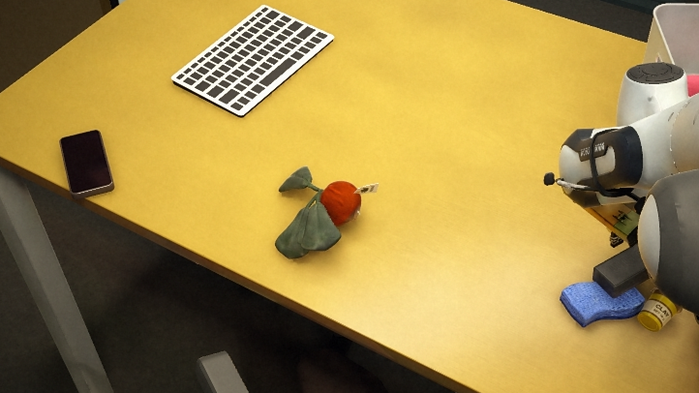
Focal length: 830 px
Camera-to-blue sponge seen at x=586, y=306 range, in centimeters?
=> 124cm
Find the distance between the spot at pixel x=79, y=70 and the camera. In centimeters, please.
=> 168cm
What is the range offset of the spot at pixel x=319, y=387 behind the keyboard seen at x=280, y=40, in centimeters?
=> 40cm
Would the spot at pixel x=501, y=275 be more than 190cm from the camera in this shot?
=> no
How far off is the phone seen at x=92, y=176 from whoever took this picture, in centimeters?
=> 145cm
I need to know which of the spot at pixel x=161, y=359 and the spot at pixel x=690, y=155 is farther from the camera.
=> the spot at pixel x=161, y=359
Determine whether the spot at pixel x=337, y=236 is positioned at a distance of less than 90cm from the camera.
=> no
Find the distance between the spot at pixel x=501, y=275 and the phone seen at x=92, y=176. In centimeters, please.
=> 72cm
